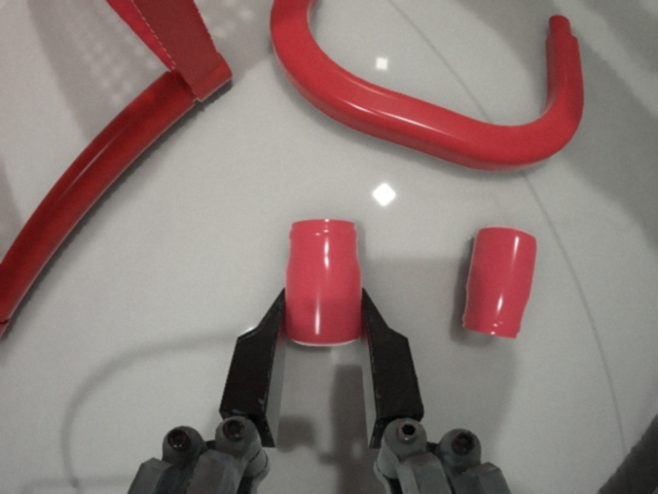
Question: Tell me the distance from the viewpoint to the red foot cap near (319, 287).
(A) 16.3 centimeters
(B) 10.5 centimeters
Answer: B

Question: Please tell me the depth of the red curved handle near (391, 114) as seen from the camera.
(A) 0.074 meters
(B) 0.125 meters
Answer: B

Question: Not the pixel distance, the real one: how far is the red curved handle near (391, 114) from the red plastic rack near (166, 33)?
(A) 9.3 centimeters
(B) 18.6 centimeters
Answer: A

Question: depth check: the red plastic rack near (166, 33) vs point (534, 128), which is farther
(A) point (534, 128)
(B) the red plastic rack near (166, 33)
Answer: A

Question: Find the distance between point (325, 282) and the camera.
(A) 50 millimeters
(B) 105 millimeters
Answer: B

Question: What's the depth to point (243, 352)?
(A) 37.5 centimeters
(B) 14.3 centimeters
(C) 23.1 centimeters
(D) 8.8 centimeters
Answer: D

